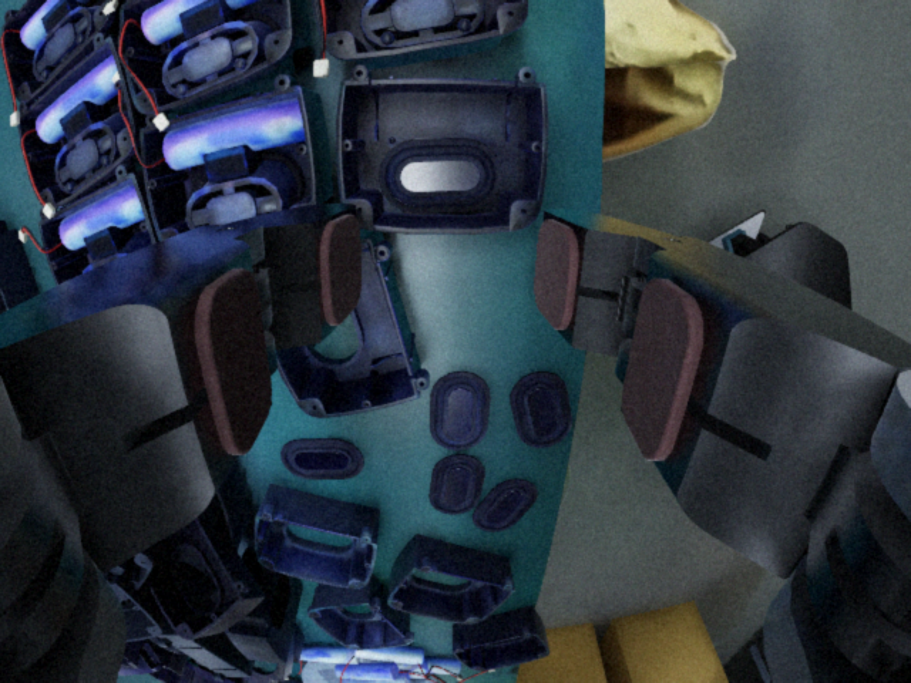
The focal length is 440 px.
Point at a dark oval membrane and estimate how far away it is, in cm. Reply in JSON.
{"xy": [530, 400], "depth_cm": 23.0}
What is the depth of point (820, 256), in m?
0.687
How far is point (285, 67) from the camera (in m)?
0.144
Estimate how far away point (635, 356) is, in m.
0.079
